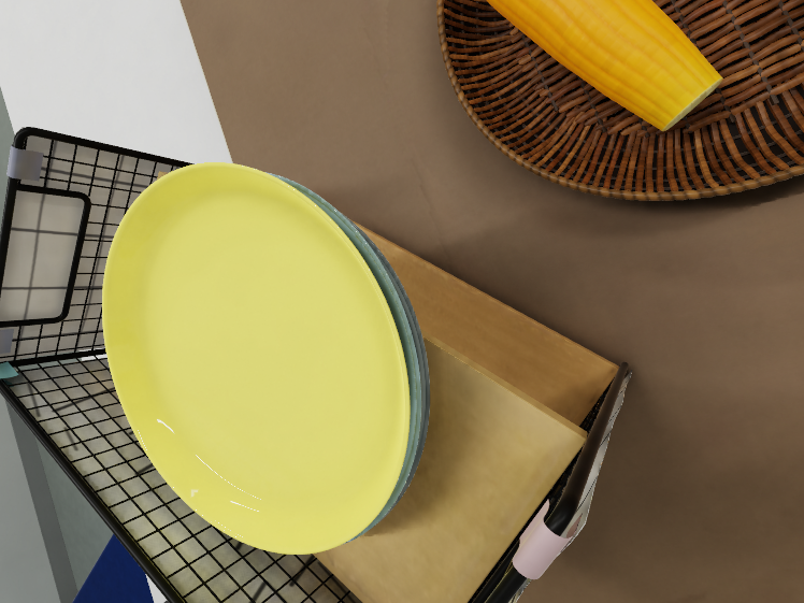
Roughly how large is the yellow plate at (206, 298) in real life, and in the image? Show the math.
Real size ≈ 18.4 cm
Opposite edges: (164, 175), (347, 541)
Size in the image = √((347 − 164)² + (541 − 175)²) = 409 px
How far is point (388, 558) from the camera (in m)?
0.23
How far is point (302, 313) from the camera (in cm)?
20.2
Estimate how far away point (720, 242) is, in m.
0.27
